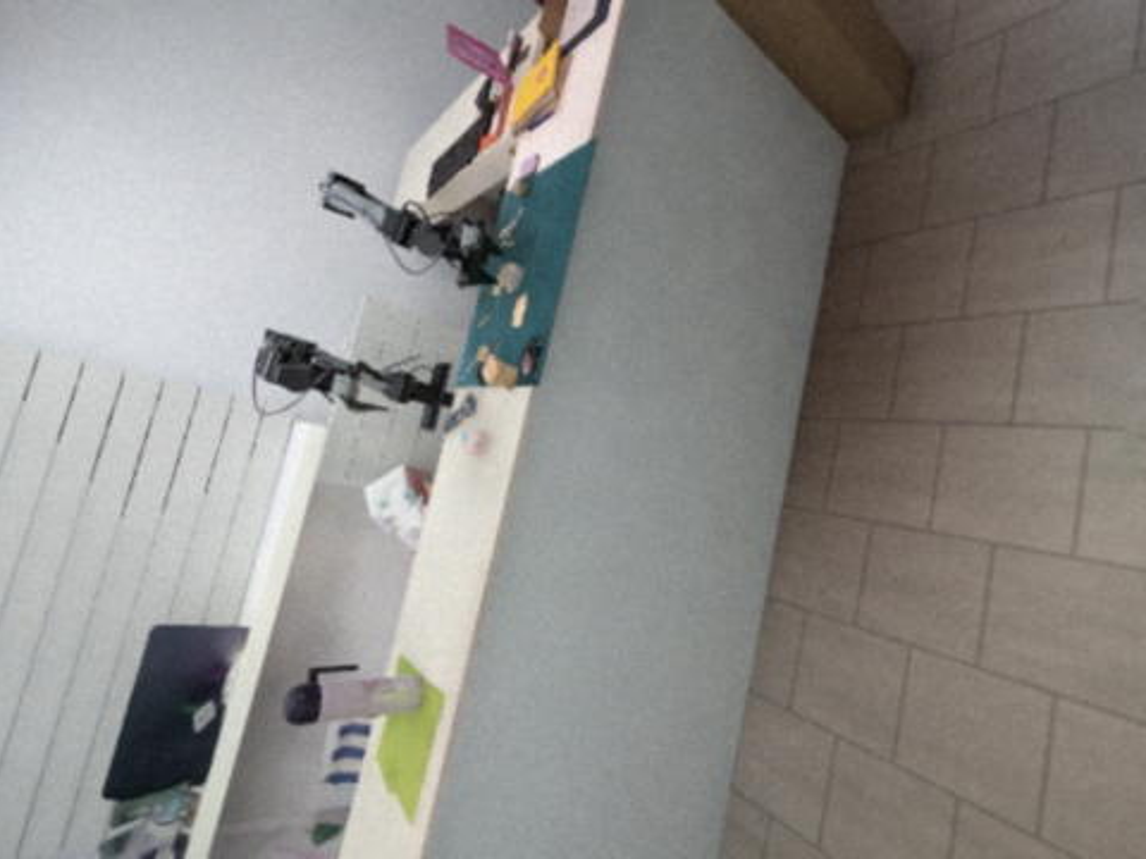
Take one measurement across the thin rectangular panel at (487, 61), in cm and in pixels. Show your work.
Real size ≈ 21.9 cm
Opposite edges: (446, 36), (510, 75)
Apparent size = √((510 - 446)² + (75 - 36)²) = 75 px
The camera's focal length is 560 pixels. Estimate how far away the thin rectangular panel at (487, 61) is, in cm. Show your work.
Distance = focal length · real size / apparent size = 560 · 21.9 / 75 = 163.5 cm
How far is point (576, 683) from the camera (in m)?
1.388
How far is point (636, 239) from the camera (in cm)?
143.6
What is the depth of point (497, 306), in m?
1.497
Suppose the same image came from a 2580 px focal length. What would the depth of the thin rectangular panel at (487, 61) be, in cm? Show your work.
Distance = focal length · real size / apparent size = 2580 · 21.9 / 75 = 753.4 cm
